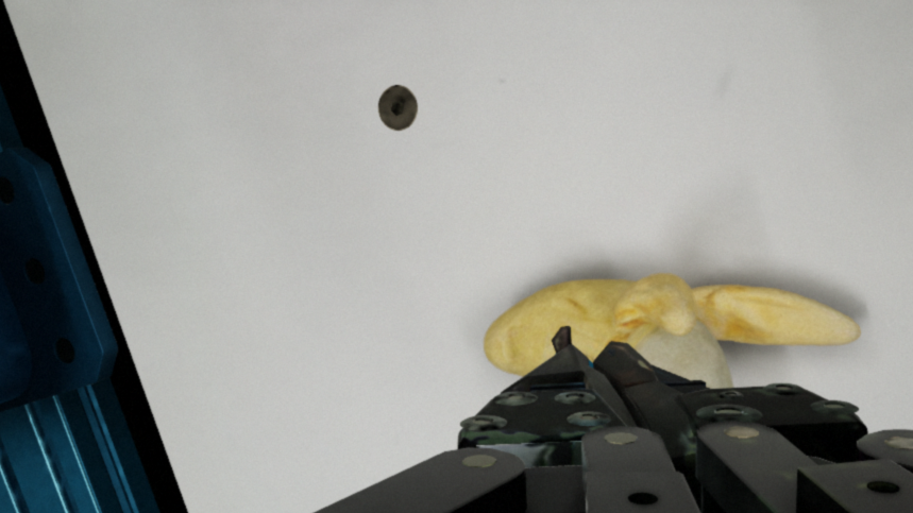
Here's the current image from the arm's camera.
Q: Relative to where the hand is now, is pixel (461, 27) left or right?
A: Left, I think.
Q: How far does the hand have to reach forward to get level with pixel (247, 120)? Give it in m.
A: Pixel (247, 120): 0.26 metres.
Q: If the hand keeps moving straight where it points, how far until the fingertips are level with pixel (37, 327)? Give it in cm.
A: About 31 centimetres, forward only.
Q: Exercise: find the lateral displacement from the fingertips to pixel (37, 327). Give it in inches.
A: 11 inches to the left to line up with pixel (37, 327).
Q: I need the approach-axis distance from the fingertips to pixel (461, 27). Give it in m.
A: Pixel (461, 27): 0.21 metres.
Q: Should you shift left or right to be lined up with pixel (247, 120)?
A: Left, that's it.
